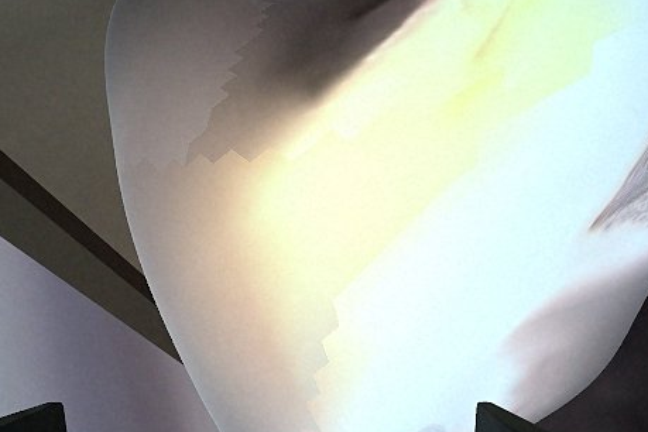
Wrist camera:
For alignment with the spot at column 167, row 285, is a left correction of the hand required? Yes
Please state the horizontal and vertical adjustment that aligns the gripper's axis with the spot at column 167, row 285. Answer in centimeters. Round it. Left 8 cm and down 4 cm
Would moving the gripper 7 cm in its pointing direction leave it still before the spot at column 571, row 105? Yes
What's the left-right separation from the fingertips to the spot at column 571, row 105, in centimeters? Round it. Right 12 cm
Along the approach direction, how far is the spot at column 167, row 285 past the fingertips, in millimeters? Approx. 191 mm
